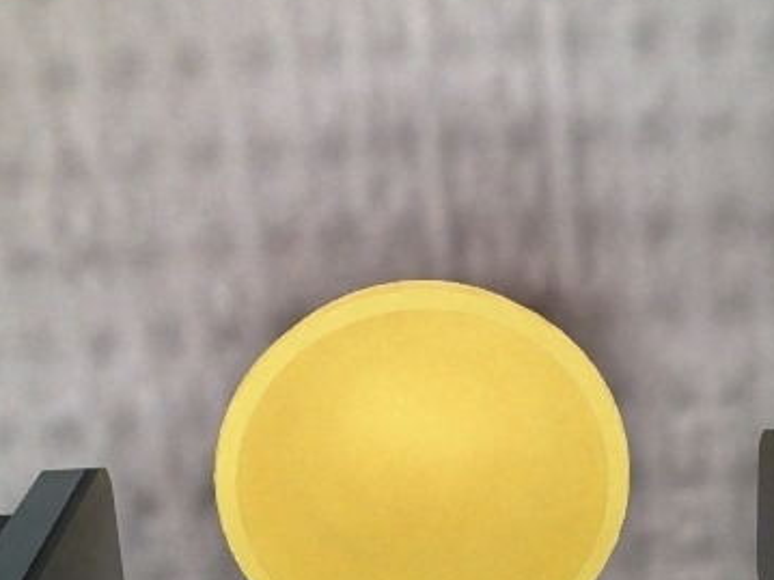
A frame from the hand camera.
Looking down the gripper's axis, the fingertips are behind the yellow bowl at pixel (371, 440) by 21 mm.
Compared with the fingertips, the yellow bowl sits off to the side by 8 mm left.
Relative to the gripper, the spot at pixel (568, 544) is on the right.
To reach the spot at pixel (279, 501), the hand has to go left.
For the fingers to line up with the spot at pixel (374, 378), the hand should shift 7 mm left.
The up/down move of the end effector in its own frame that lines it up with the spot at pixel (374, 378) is 10 mm up.
